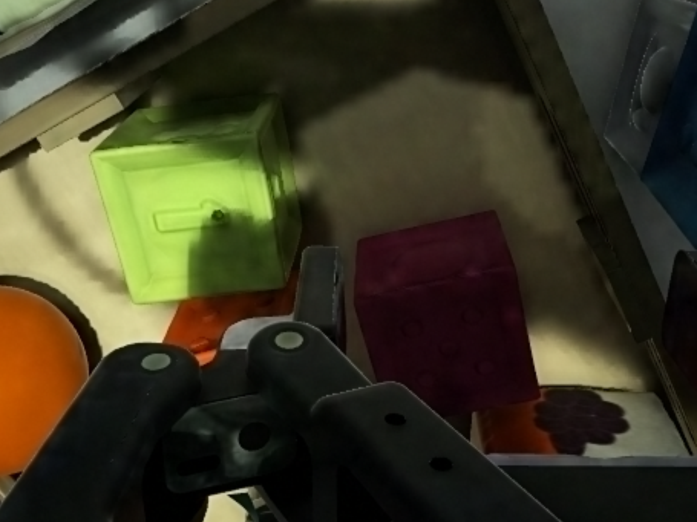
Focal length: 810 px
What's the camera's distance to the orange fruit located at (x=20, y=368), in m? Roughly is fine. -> around 0.28 metres
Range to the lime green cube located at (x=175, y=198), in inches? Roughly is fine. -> around 10 inches
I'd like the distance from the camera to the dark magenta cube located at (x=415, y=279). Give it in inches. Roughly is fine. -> around 11 inches
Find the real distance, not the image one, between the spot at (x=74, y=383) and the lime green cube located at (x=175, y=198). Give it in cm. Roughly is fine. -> around 9 centimetres
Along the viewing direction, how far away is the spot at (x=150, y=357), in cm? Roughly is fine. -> around 11 centimetres
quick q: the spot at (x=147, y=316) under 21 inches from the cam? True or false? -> true
